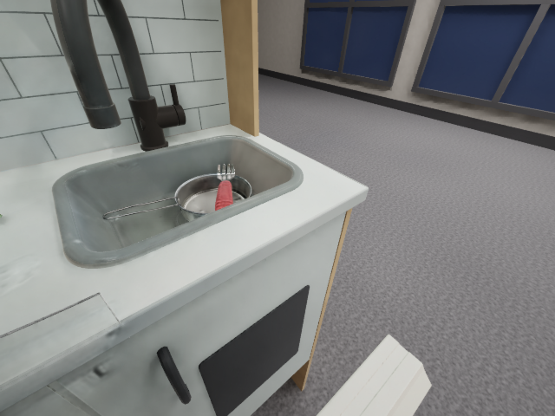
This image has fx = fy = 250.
Input: Given the fork seen at column 225, row 196 and pixel column 488, row 252, return the one closer to the camera.
Output: fork seen at column 225, row 196
Input: Tell me the distance between the camera and pixel column 323, row 284. [inches] A rough figure will do. Just the number.
Output: 15
Input: Of the tap spout seen at column 87, row 61 and the tap lever seen at column 181, row 113, which one is farther from the camera?
Output: tap lever
Input: Find the depth of the silver metal pot seen at column 199, row 197. [inches] A rough figure will do. Just the number.
Output: 14
Input: What is the direct line distance between the tap spout seen at column 87, row 61 and the fork seen at column 225, row 196 in inches? A rough figure will do. Just the number.
Output: 7
Input: Which is the far one, pixel column 185, row 129 or pixel column 302, row 259?
Output: pixel column 185, row 129
